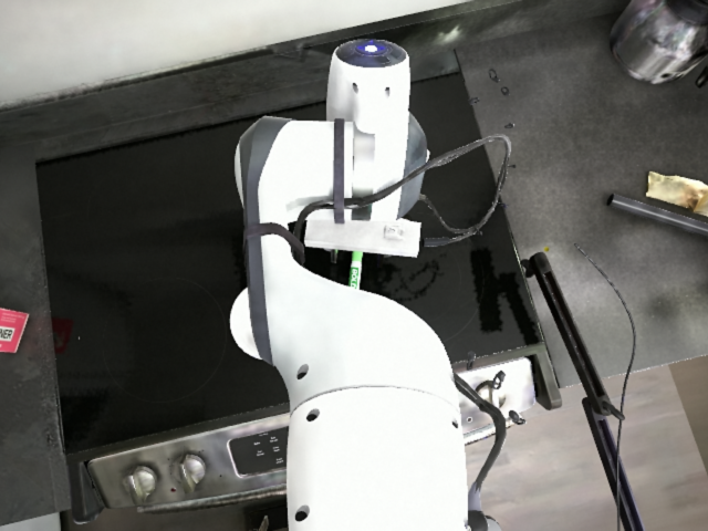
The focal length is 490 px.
How far into the scene is the stove knob at pixel x=190, y=466, counting from the camera? In mm, please. Digits only.
772
How far back from the lens is the pink sweetener box at pixel x=7, y=324? In mm, please. Digits only.
784
How far from the camera would you say the steel coffee carafe at pixel x=676, y=42 is? In mm, please. Digits only.
815
